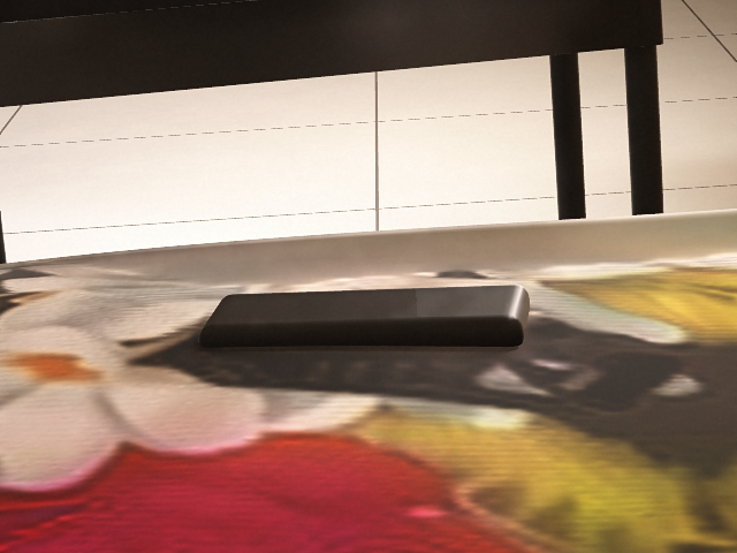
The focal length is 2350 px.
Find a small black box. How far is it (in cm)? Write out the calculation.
Pixel: (504, 315)
Edge pixels: (209, 316), (528, 315)
Span in the image = sqrt((528 - 209)^2 + (316 - 315)^2) = 319 px
Physical span: about 10.9 cm
Depth = focal length * physical span / span in the image = 2350 * 10.9 / 319 = 80.3 cm
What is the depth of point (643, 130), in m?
1.048
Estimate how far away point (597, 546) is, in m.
0.602
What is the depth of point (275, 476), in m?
0.670
